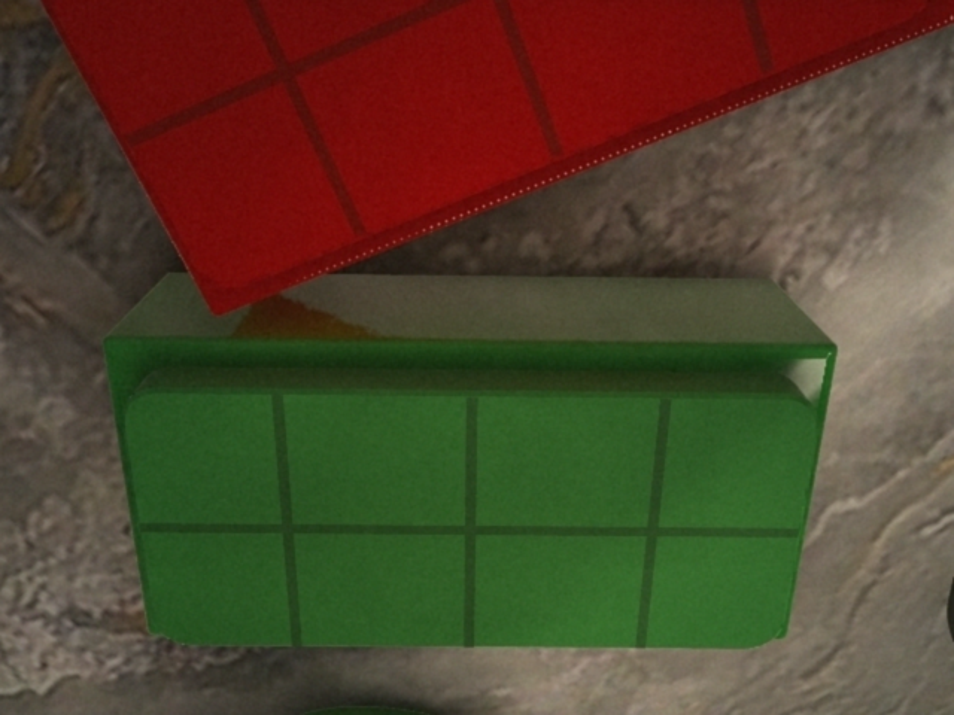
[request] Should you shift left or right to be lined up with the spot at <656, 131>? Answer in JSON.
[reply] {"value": "right"}
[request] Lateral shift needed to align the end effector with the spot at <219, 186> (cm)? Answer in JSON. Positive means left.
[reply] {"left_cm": 1.8}
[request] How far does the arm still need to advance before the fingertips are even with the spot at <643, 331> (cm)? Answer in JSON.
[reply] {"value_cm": 1.3}
